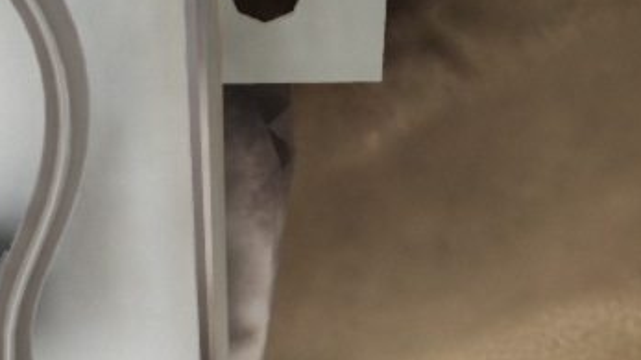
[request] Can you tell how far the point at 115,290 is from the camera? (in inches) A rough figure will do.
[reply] Roughly 5 in
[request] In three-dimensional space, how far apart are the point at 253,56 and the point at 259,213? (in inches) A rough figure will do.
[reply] Roughly 1 in
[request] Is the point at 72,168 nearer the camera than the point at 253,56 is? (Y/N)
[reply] Y
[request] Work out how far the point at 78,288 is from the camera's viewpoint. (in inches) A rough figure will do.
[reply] Roughly 5 in
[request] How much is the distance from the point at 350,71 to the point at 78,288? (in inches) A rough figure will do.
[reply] Roughly 2 in
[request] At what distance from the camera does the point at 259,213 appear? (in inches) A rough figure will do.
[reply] Roughly 5 in
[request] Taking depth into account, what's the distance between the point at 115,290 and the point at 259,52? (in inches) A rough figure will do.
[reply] Roughly 2 in
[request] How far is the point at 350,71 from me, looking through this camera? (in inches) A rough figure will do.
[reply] Roughly 5 in
